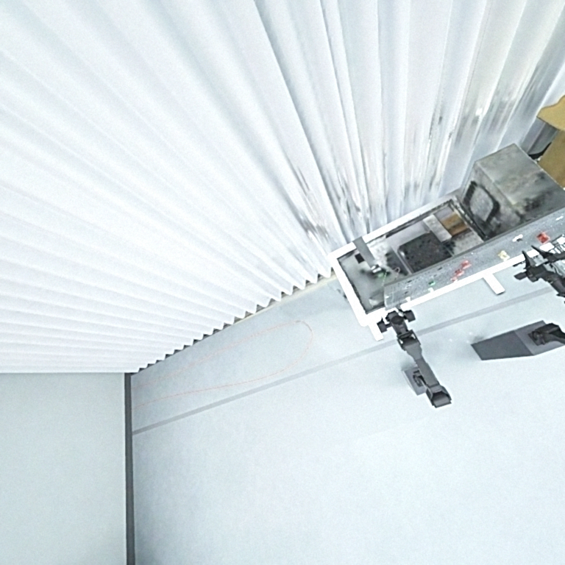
- estimated depth of the light grey block at (433,221): 1.56 m
- camera-to-spot at pixel (438,439) distance: 1.89 m
- the spot at pixel (355,436) distance from lens: 2.12 m
- est. distance the spot at pixel (541,480) to the light grey block at (433,221): 1.90 m
- the spot at pixel (541,480) camera distance: 1.61 m
- lens-to-spot at pixel (541,110) distance: 1.78 m
- depth to the spot at pixel (327,346): 2.46 m
- camera-to-spot at pixel (510,473) distance: 1.67 m
